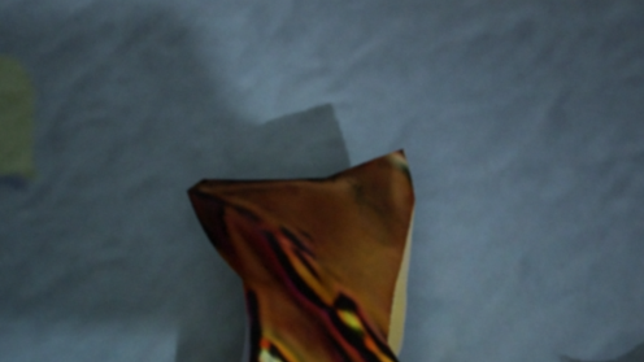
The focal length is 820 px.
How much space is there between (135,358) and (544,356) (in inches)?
4.12

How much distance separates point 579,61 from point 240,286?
11.2cm

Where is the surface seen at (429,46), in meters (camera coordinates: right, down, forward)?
(0.030, -0.038, 0.234)

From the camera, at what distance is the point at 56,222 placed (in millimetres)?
222

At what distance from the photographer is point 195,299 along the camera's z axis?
21.4 centimetres

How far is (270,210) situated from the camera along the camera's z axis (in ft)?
0.593

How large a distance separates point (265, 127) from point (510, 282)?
0.078 m

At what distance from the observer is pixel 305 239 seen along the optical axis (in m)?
0.180

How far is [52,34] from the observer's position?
237 millimetres

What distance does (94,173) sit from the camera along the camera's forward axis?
22.5 cm

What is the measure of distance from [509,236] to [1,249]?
136mm

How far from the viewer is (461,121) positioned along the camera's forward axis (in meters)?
0.228

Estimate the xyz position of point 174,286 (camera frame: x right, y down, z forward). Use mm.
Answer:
(-39, 28, 216)

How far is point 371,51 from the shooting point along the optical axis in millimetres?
233

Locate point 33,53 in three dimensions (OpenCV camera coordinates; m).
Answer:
(-0.083, -0.037, 0.236)

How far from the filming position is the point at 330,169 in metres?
0.224

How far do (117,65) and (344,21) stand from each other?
6.6 centimetres

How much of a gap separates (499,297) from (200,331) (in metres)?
0.078
